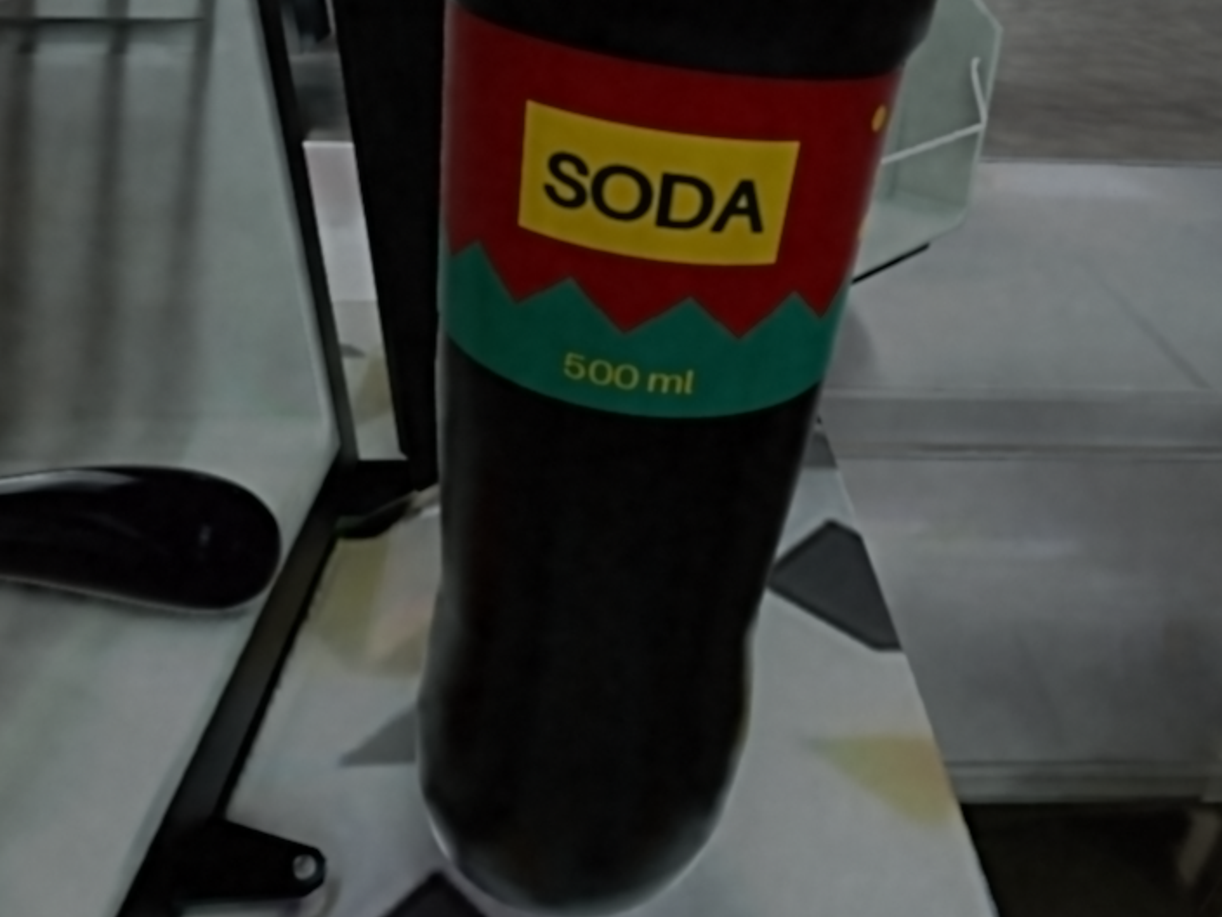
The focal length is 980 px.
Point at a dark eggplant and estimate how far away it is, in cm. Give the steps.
Position in the image: (190, 521)
Edge pixels: (52, 587), (67, 467)
Size in pixels = sqrt((67 - 52)^2 + (587 - 467)^2) = 121 px
True size: about 4.0 cm
Depth = focal length * true size / size in pixels = 980 * 4.0 / 121 = 32.4 cm
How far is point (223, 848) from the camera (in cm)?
30.7
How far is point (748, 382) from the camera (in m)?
0.128
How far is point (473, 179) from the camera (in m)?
0.121
